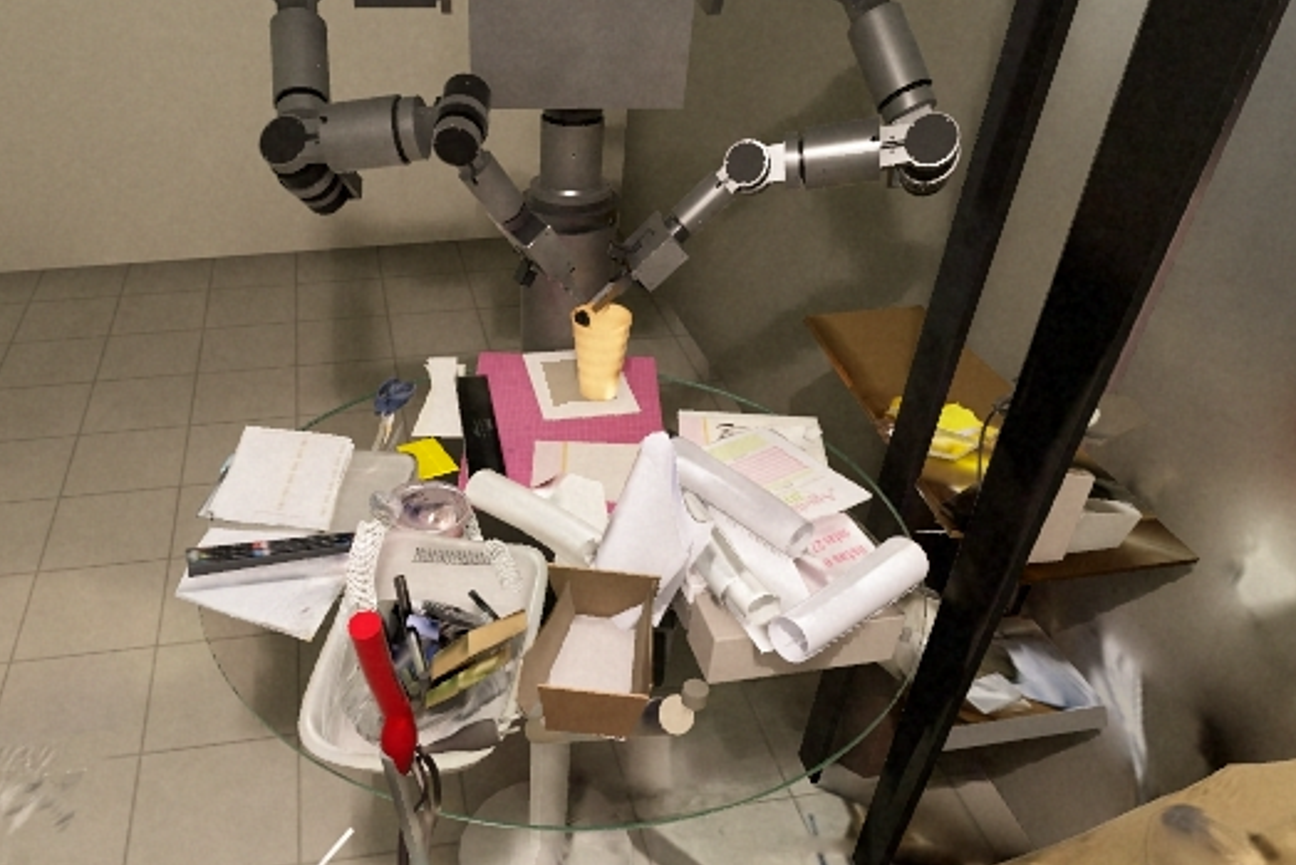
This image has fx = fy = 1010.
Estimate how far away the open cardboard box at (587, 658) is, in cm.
109.6
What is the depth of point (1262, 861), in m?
1.00
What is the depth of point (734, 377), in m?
3.02
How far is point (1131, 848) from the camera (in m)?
1.06
